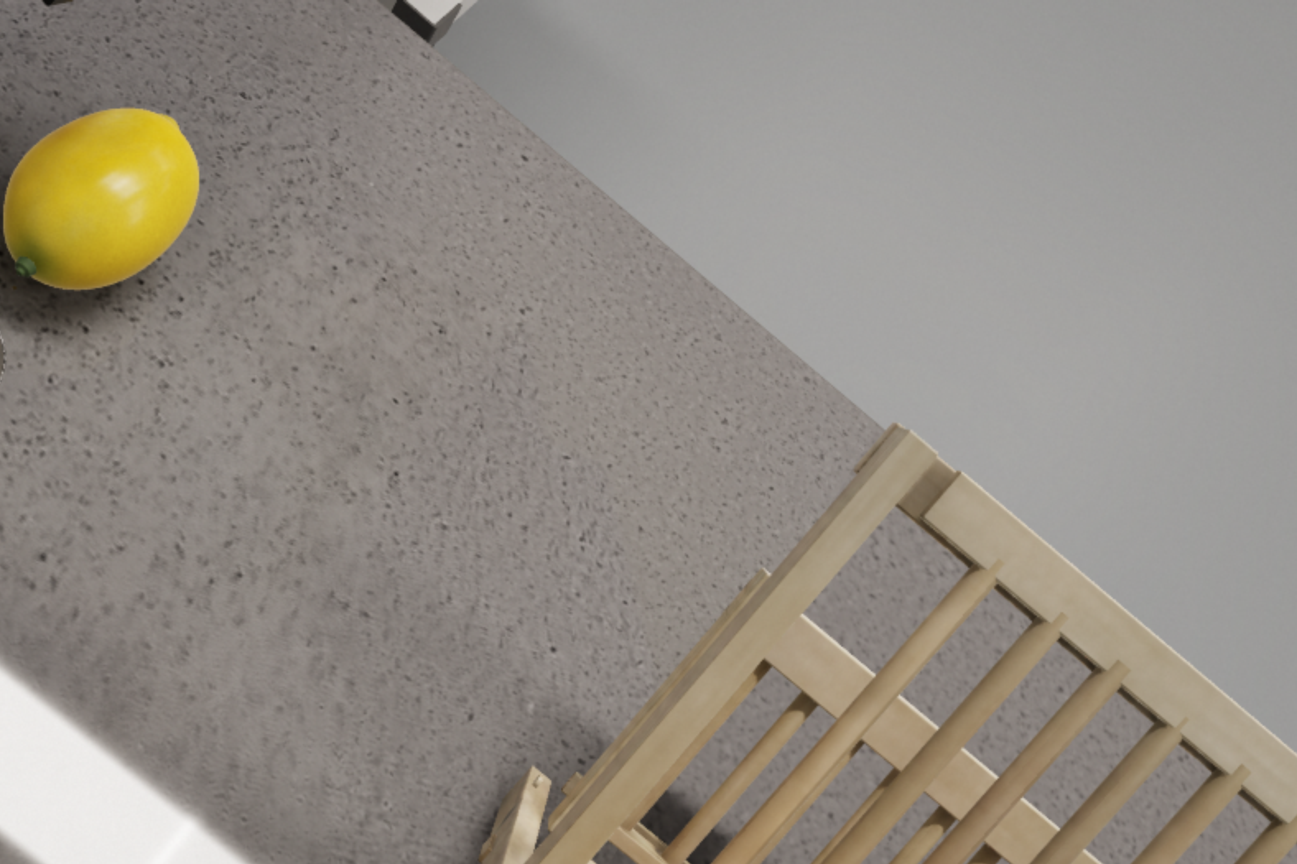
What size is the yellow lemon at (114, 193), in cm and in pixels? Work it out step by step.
True span ≈ 7.7 cm
Edge pixels: (3, 233), (197, 165)
Apparent span = √((197 − 3)² + (233 − 165)²) = 206 px
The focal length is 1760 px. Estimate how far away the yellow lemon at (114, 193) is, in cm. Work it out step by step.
Depth = focal length × true span / apparent span = 1760 × 7.7 / 206 = 65.8 cm
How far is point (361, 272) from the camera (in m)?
0.757
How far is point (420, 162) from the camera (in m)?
0.798
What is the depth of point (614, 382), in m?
0.791
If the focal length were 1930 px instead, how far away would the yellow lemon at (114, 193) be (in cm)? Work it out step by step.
Depth = focal length × true span / apparent span = 1930 × 7.7 / 206 = 72.1 cm
